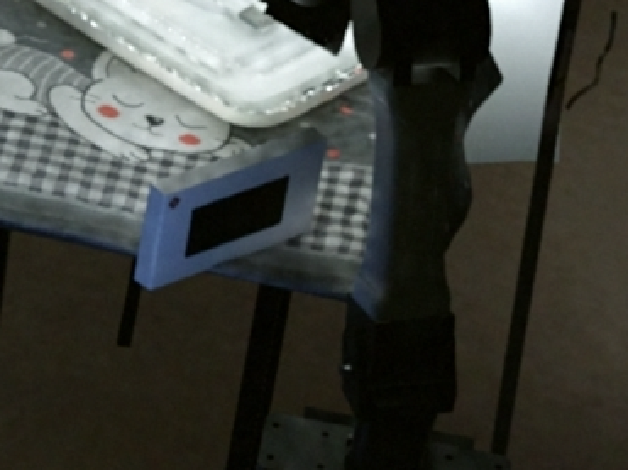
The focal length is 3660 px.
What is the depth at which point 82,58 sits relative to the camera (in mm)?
3300

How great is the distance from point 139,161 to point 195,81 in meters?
0.13

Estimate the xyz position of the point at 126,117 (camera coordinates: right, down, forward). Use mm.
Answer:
(-166, -104, 3234)

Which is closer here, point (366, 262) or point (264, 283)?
point (366, 262)

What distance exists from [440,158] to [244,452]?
0.64 meters

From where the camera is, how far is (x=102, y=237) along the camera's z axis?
3.09 m

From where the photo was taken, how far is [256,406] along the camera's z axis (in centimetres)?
330.2

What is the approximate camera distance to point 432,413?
286.0cm

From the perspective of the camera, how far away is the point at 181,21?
3.36m

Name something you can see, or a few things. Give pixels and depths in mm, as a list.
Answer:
- thin box (242, 186): 3048 mm

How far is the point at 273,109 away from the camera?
10.725ft

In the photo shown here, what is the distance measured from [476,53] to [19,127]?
587mm

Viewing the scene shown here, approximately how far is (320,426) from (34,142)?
42.6 centimetres

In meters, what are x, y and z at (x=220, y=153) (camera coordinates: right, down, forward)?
(-0.082, -0.072, 3.218)

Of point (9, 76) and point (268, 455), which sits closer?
point (268, 455)

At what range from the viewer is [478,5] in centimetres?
274.2

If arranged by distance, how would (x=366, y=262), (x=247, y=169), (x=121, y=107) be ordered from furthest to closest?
(x=121, y=107)
(x=247, y=169)
(x=366, y=262)

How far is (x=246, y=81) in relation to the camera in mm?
3290
